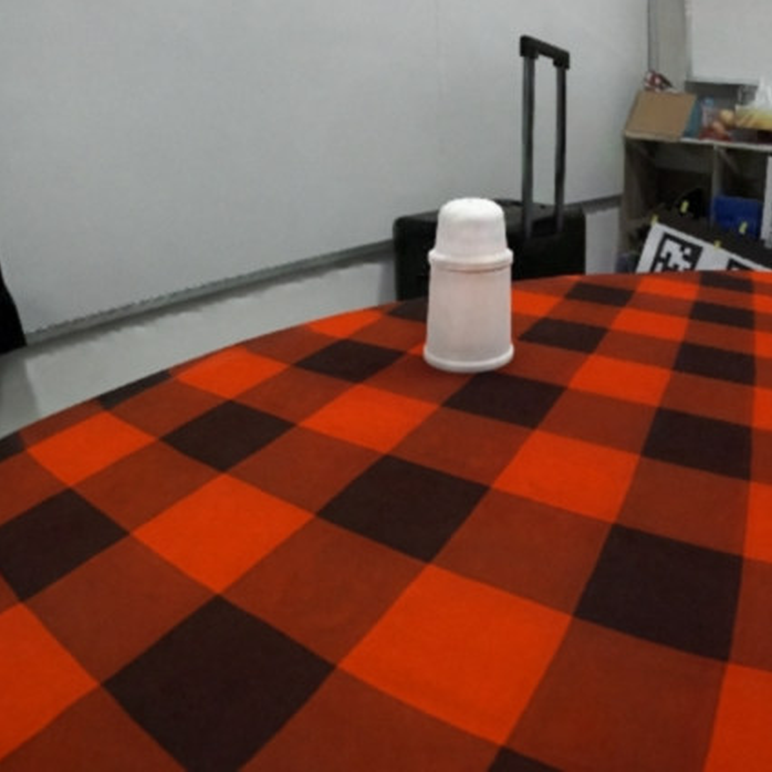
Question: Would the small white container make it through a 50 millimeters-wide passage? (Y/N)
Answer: Y

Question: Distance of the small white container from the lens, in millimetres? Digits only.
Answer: 250

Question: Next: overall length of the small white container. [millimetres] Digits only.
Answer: 75

